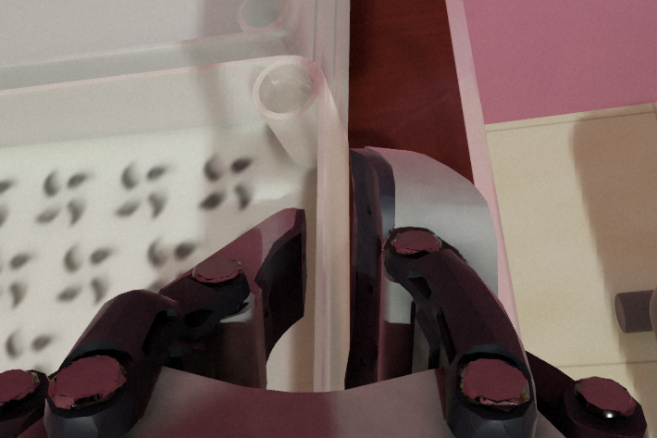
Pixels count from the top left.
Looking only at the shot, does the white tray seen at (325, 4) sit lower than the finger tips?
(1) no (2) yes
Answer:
(1) no
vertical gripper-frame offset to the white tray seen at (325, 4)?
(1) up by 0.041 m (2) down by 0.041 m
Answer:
(1) up by 0.041 m
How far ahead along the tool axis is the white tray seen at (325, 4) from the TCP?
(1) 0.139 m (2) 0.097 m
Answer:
(1) 0.139 m
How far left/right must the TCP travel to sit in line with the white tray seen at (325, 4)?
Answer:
Left by 0.006 m.
